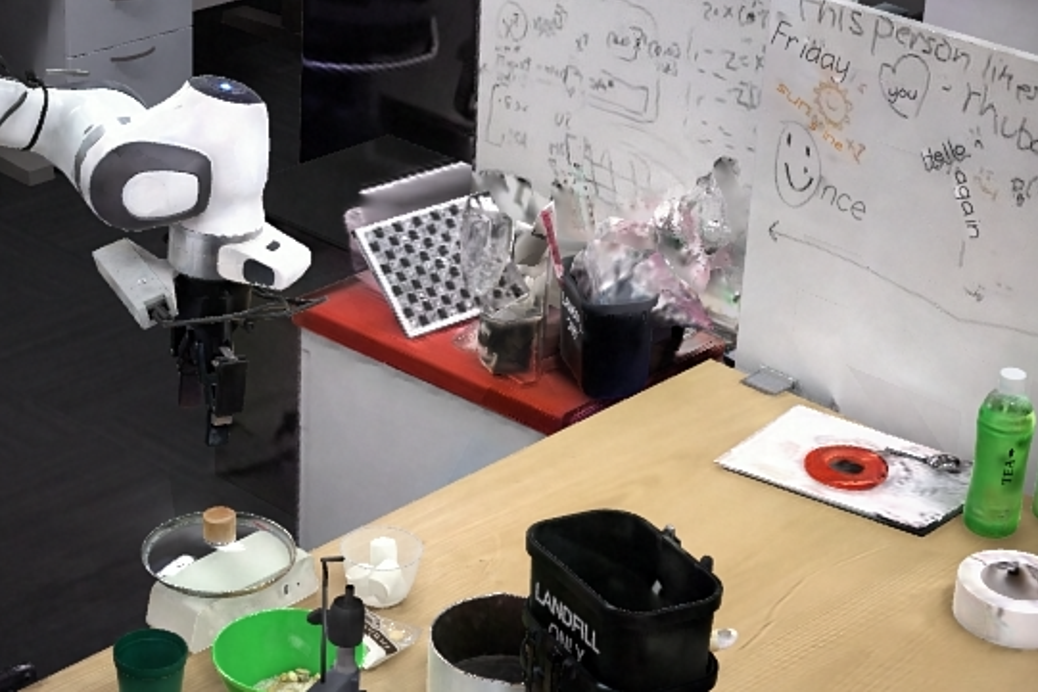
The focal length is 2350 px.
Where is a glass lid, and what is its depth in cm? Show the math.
Location: (208, 553)
Edges: (140, 552), (296, 552)
Size in pixels = 296 - 140 = 156 px
Physical size: about 17.1 cm
Distance = focal length * physical size / size in pixels = 2350 * 17.1 / 156 = 257.6 cm
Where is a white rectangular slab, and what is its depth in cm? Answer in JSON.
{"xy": [920, 485], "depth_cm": 289.5}
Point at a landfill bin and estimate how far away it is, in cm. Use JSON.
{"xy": [563, 669], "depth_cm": 213.5}
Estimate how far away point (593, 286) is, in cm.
346.5
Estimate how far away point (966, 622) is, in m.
2.613
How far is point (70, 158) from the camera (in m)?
2.129
